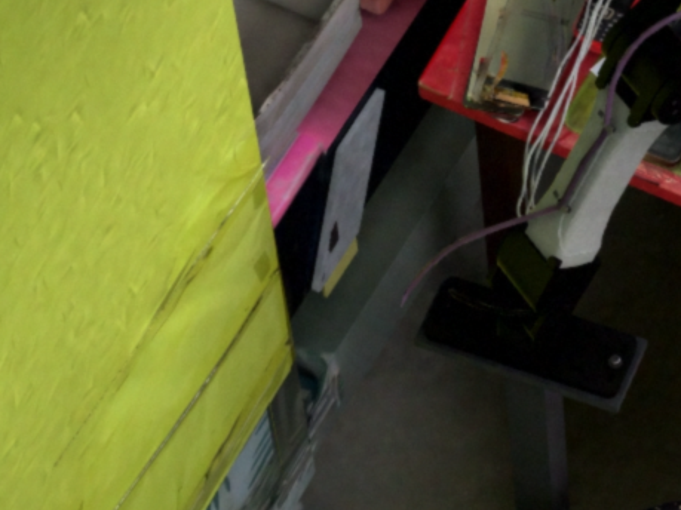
Prompt: distance from camera to pixel <94, 178>? Use metres. Tell me briefly.
Response: Estimated at 3.50 m.

Prompt: distance from camera to pixel <98, 401>? Use metres. Tell me briefly.
Response: Estimated at 3.72 m.

Prompt: distance from camera to pixel <217, 350>? Use metres. Tell me briefly.
Response: Estimated at 3.97 m.

